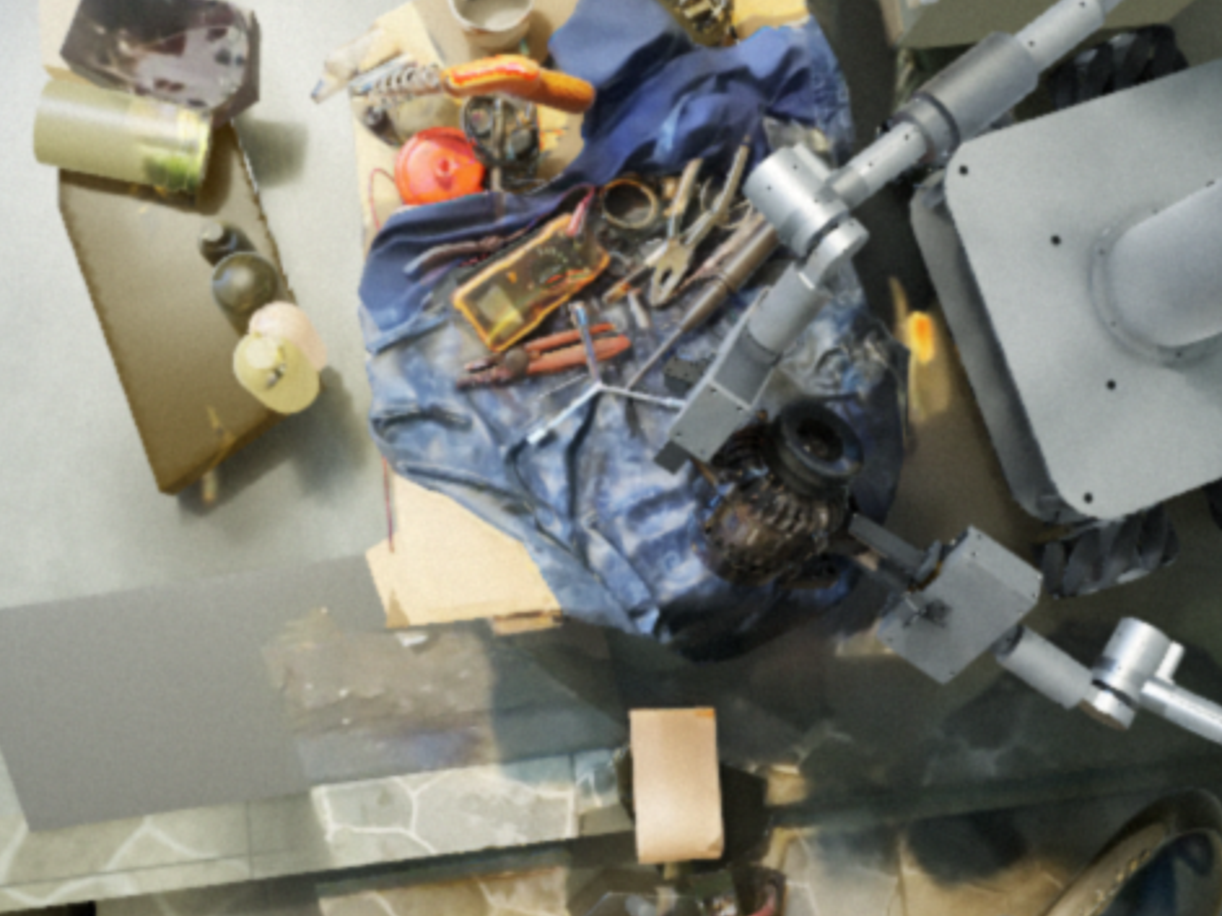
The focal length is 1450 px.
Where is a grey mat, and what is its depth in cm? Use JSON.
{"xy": [141, 709], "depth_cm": 179.9}
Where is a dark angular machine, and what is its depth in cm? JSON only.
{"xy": [722, 906], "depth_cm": 191.5}
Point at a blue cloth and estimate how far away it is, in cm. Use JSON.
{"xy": [631, 37], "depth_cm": 143.3}
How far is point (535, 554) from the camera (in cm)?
142.5
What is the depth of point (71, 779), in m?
1.78
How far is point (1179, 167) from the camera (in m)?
1.79
